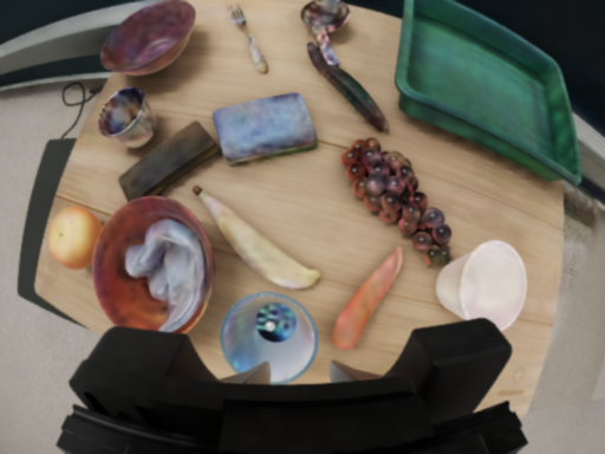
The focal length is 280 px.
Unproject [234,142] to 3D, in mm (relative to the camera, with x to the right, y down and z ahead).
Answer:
(-79, -98, 306)

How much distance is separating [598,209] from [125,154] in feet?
5.858

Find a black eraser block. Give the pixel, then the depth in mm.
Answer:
(196, 144), 299 mm

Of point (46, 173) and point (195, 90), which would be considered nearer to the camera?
point (195, 90)

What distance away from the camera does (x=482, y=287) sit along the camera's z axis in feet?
0.939

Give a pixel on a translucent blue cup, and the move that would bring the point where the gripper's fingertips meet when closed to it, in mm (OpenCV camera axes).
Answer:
(275, 335), offset (-27, 37, 140)

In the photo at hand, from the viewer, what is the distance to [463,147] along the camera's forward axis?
0.334 m

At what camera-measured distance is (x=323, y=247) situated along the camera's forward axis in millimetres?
307

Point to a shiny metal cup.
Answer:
(134,111)

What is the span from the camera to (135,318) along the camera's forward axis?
0.250 meters

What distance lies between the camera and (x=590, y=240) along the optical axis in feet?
2.578

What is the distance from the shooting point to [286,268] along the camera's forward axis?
0.914 feet

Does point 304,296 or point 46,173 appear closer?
point 304,296

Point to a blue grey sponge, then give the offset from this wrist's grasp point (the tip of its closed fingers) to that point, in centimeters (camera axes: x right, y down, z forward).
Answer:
[249,140], offset (-5.9, -18.1, 16.1)

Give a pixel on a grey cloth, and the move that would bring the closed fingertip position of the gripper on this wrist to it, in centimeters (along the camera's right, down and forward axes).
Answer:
(187, 271), offset (-11.9, -3.4, 12.6)

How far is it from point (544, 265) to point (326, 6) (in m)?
0.530

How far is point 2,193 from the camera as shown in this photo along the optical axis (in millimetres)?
766

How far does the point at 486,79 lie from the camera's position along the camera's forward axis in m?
0.354

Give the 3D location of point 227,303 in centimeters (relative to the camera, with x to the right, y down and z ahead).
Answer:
(-8.4, 8.5, 29.4)

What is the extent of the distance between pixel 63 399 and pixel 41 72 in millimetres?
1507

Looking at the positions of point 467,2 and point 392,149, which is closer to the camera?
point 392,149

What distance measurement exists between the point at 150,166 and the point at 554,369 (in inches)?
56.55

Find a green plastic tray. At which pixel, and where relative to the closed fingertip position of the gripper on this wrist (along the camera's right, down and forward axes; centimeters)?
[514,77], offset (39.9, -36.1, 21.5)
